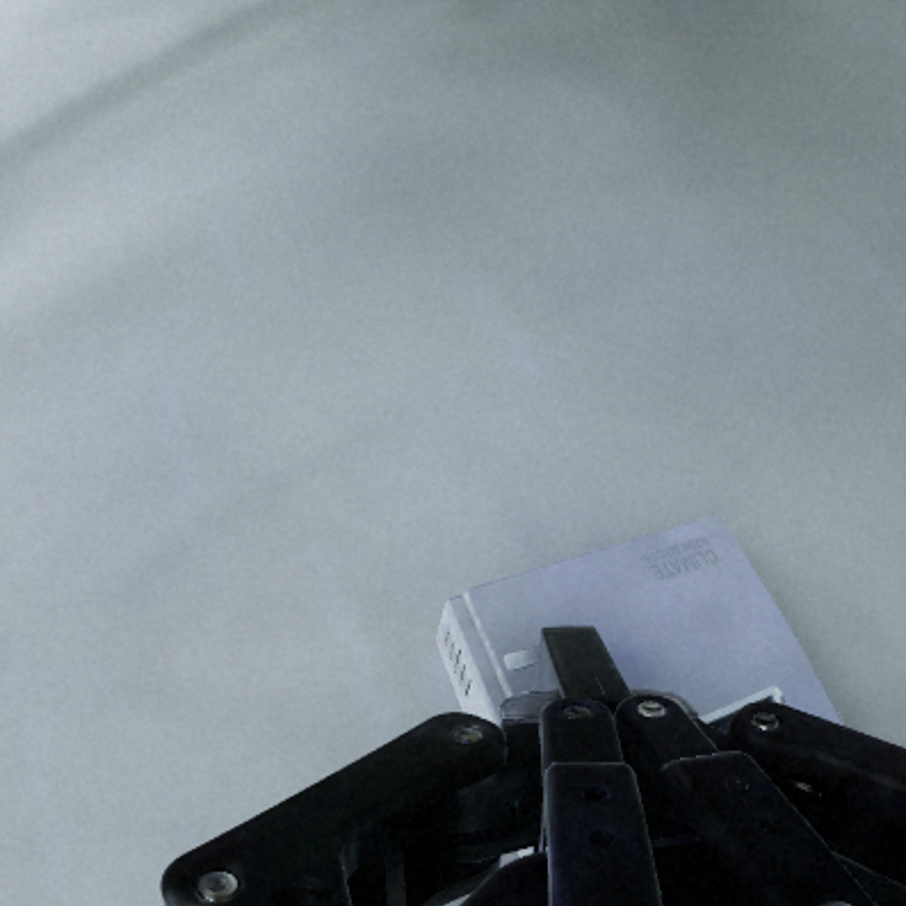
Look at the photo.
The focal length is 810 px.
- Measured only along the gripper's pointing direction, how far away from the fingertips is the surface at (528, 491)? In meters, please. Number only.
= 0.082
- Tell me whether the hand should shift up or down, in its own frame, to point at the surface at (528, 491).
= up
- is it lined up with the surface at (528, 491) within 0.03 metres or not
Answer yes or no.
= Yes.
